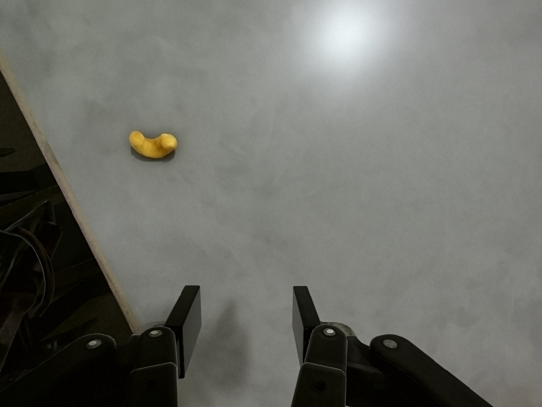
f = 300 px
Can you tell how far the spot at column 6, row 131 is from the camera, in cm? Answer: About 96.2 centimetres.
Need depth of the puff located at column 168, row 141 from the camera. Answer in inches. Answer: About 9.2 inches.
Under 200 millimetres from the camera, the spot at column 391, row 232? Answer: No.
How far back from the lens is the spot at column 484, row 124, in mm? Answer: About 272 millimetres.
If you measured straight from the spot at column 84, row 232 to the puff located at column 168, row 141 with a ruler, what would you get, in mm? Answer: About 122 millimetres.
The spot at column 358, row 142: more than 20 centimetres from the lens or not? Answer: Yes.
